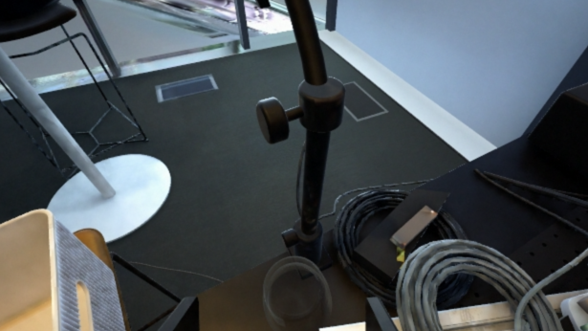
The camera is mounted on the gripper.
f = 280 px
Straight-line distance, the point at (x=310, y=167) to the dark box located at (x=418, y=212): 19.0 cm.
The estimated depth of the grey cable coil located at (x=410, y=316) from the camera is 23.7 cm.
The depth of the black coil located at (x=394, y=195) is 40.2 cm.
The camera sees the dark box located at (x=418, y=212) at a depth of 34.3 cm.
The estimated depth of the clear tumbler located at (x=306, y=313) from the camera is 24.7 cm.
